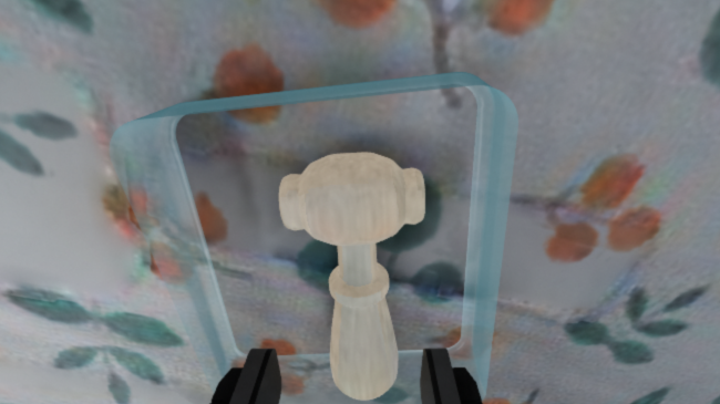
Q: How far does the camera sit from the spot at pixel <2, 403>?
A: Estimated at 8.5 in.
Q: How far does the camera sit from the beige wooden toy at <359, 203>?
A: Estimated at 4.2 in.
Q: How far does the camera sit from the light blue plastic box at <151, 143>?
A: Estimated at 4.8 in.
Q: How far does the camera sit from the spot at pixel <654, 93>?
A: Estimated at 4.6 in.
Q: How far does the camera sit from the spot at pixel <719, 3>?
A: Estimated at 4.2 in.
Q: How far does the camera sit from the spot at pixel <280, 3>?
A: Estimated at 4.4 in.
